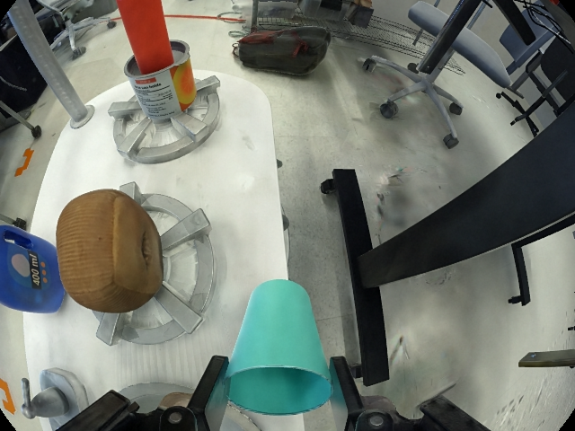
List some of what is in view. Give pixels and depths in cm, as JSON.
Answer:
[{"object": "teal cup", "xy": [274, 352], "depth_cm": 8.2}, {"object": "office chair", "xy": [468, 43], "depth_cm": 51.6}, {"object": "gray chair", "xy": [79, 52], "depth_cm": 88.2}, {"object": "backpack", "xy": [272, 48], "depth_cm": 79.4}, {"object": "brown bread loaf", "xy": [101, 233], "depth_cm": 9.6}]

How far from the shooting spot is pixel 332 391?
82 mm

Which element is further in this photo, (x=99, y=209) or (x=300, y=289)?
(x=300, y=289)

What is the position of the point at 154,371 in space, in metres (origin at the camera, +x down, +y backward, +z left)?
(0.129, -0.147, 0.110)

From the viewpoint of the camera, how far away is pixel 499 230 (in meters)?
0.191

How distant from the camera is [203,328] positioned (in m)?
0.168

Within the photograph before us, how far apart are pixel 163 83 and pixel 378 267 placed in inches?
19.05

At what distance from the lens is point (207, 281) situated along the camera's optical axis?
0.561 ft

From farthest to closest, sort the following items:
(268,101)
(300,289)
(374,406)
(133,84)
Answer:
(268,101), (133,84), (300,289), (374,406)

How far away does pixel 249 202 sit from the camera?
21.3 cm

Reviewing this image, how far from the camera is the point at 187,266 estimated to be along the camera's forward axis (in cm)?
18.1

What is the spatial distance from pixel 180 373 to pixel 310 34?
1.116 m

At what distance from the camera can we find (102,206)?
102 mm

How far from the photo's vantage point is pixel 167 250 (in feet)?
0.545

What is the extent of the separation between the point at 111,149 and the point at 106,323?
18.8 cm

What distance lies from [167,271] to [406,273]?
37.1cm

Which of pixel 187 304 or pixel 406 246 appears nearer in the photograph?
pixel 187 304

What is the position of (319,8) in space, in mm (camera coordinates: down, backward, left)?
(-1062, -893, -164)
